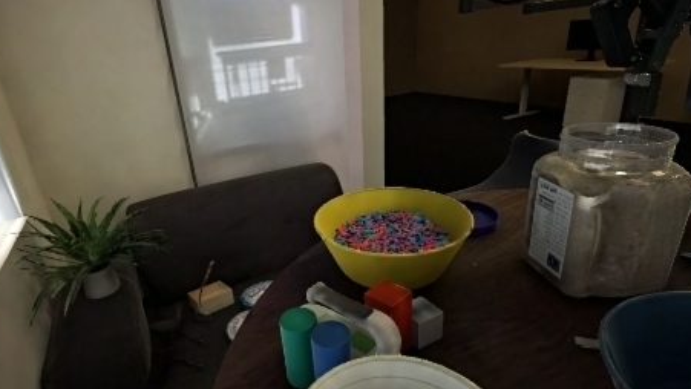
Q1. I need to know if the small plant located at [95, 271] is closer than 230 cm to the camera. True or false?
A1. true

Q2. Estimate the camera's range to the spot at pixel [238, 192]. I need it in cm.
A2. 166.6 cm

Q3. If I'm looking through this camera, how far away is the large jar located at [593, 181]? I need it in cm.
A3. 38.0 cm

